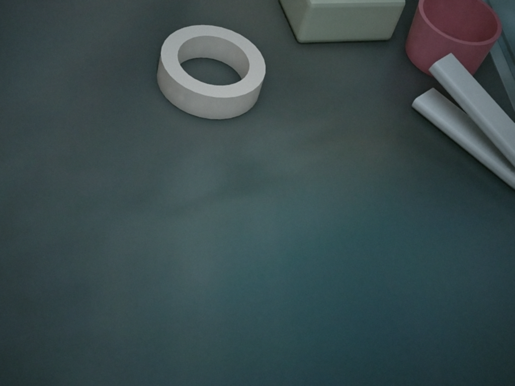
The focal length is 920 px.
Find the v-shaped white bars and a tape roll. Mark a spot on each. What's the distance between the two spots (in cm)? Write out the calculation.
V-shaped white bars: pixel (491, 130), depth ≈ 55.3 cm
Tape roll: pixel (198, 44), depth ≈ 56.8 cm
Offset across the image ≈ 18.5 cm
Depth offset = 56.8 - 55.3 = 1.5 cm
Distance = √(offset across the image² + depth offset²) = √(18.5² + 1.5²) = 18.6 cm
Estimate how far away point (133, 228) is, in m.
0.481
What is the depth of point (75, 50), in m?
0.559
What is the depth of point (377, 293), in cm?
48.8
